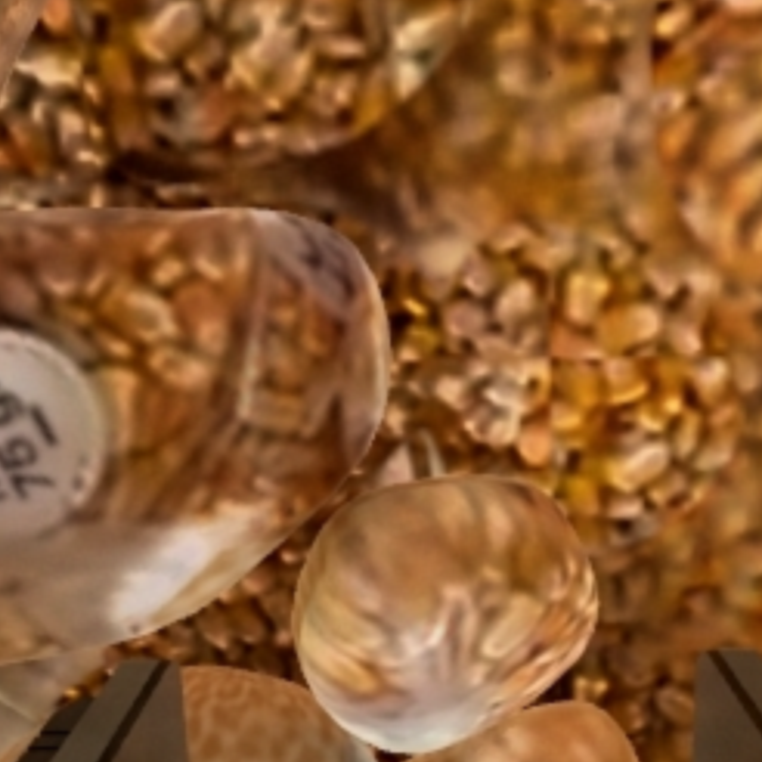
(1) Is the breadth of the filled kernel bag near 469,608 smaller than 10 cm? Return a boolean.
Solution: true
